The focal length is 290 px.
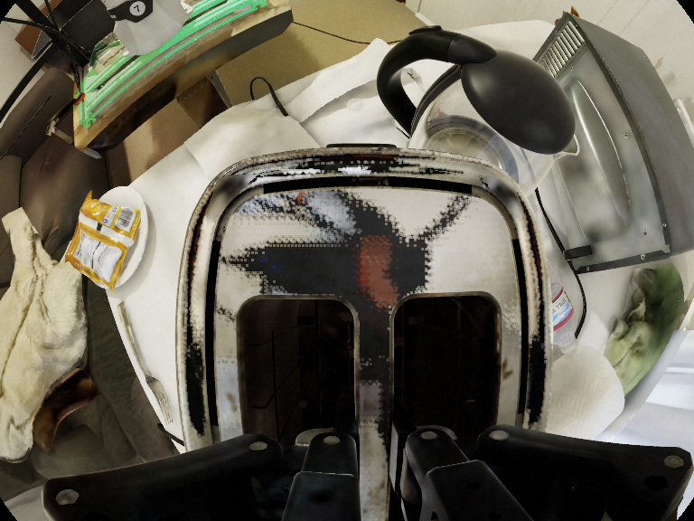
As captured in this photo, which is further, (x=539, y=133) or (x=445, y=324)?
(x=539, y=133)

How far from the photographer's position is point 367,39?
128.8 centimetres

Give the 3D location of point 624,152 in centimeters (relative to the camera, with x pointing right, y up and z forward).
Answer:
(32.8, 12.7, 21.1)

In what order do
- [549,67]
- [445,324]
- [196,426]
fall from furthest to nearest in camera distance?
1. [549,67]
2. [445,324]
3. [196,426]

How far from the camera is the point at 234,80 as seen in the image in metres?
1.260

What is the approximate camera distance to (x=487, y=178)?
0.091 m

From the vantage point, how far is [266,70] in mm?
1265

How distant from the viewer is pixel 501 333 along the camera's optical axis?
0.282 feet

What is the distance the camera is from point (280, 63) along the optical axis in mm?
1269

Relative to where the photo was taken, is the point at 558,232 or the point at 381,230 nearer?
the point at 381,230

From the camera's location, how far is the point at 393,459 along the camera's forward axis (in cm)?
7.5

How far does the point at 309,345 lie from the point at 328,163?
16.0cm

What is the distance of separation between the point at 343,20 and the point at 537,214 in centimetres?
168.8

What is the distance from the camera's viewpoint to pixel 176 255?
0.374 m

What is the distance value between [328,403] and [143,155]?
162.1 centimetres

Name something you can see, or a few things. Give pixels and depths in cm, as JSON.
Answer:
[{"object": "silver fork", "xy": [158, 386], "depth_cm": 34.5}, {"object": "orange snack bag", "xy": [120, 228], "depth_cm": 36.4}, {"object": "green towel", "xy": [664, 287], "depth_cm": 31.8}, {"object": "glass electric kettle", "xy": [492, 93], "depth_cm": 17.4}, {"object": "white plate", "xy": [126, 200], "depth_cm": 38.0}]

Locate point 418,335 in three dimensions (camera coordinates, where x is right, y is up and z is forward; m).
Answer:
(0.054, -0.056, 0.208)

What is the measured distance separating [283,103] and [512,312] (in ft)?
1.456
